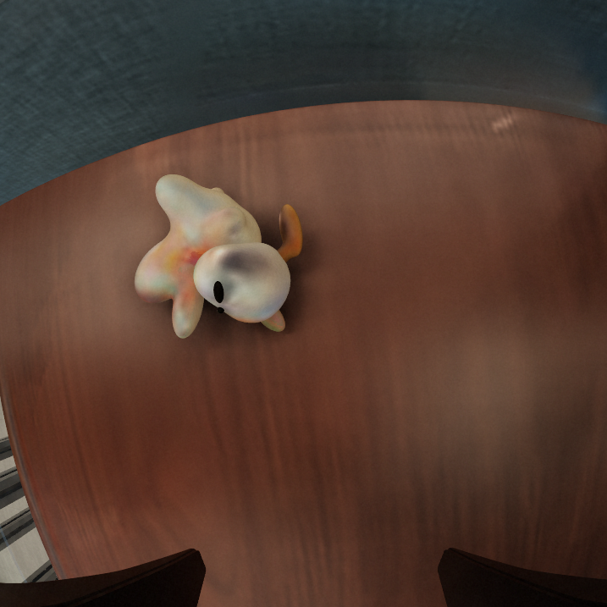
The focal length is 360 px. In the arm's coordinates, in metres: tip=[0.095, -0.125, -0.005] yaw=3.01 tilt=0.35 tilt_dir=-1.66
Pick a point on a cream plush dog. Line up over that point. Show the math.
Cream plush dog: pixel (233, 255)
Where the gripper would land: (322, 494)
Offset right in the picture ≈ -0.030 m
Offset up in the picture ≈ 0.095 m
Picture right, in the arm's axes = (cos(yaw), sin(yaw)) = (cos(3.01), sin(3.01)) = (-0.991, 0.131)
Picture up, in the arm's axes = (-sin(yaw), cos(yaw)) = (-0.131, -0.991)
Move = offset right × picture right + offset up × picture up = -0.030 × (-0.991, 0.131) + 0.095 × (-0.131, -0.991) = (0.017, -0.098) m
New position = tip + move = (0.095, -0.125) + (0.017, -0.098) = (0.112, -0.223) m
Distance to move = √(0.017² + (-0.098)²) = 0.099 m
Lined up already (within 0.02 m)? 0.099 ≥ 0.02, so no
